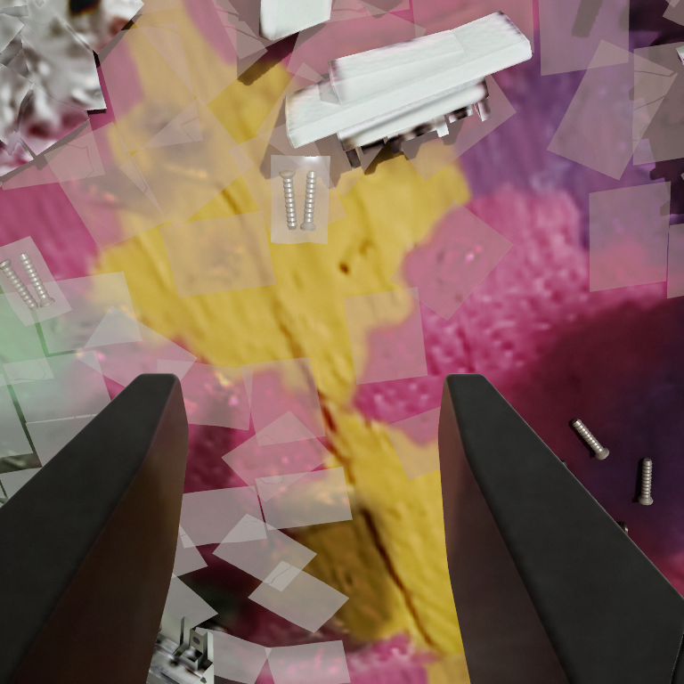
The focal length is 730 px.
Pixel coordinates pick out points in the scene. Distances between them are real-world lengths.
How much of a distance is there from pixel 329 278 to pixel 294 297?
12 millimetres

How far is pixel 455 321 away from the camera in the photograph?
209mm

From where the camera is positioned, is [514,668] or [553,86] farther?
[553,86]

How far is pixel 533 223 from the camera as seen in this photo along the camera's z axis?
196mm

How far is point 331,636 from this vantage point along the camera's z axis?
0.857ft

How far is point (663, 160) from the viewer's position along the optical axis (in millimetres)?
189

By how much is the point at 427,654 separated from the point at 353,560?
0.167 feet

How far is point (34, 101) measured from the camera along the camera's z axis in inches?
6.96

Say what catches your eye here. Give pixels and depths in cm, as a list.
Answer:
- clear screw packet (291, 199): 18.9 cm
- silver screw (598, 451): 22.2 cm
- empty wrapper (133, 343): 21.1 cm
- white plastic fitting (367, 104): 16.1 cm

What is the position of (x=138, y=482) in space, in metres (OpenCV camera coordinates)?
(-0.018, 0.012, 0.065)

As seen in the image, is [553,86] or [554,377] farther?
[554,377]

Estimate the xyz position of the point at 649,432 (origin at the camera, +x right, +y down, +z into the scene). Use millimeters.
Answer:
(94, 28, 224)

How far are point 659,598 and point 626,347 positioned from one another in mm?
172

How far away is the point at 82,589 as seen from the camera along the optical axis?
0.183ft

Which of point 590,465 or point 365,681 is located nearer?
point 590,465

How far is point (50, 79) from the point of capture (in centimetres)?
17.5

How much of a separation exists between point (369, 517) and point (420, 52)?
14.3cm

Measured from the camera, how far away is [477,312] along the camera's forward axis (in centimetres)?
20.7
